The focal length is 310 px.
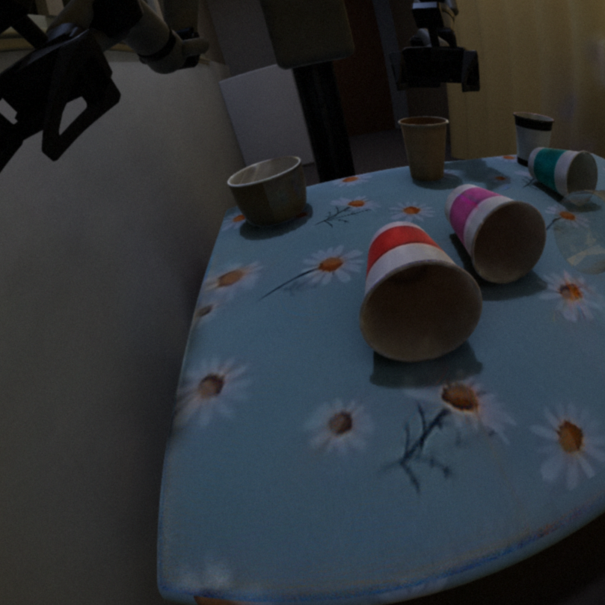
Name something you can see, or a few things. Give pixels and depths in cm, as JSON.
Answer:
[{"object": "brown paper cup", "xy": [432, 155], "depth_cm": 36.9}, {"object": "clear tumbler", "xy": [593, 237], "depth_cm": 22.1}, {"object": "ceramic mug", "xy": [280, 188], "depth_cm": 35.6}, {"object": "white paper cup", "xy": [501, 243], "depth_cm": 24.9}]

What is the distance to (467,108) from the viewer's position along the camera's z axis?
138.5 cm

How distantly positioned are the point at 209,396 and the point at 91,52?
262mm

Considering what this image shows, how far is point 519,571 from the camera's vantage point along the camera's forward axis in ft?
1.018

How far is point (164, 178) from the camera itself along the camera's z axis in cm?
85.3

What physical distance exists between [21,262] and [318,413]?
18.68 inches

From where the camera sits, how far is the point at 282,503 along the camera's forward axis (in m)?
0.147

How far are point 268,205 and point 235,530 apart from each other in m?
0.340

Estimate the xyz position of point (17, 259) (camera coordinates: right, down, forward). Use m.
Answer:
(-0.427, -0.066, 0.313)

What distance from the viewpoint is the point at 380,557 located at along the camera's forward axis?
112 millimetres

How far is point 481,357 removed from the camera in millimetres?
182

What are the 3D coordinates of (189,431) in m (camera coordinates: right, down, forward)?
(-0.082, 0.092, 0.196)

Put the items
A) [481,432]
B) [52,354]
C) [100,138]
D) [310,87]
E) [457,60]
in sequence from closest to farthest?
[481,432], [457,60], [52,354], [100,138], [310,87]

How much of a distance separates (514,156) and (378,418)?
56.1 centimetres

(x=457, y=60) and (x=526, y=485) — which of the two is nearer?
(x=526, y=485)

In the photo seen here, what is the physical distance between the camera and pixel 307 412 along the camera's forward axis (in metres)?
0.189

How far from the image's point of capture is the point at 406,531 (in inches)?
4.66

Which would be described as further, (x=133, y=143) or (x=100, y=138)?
(x=133, y=143)
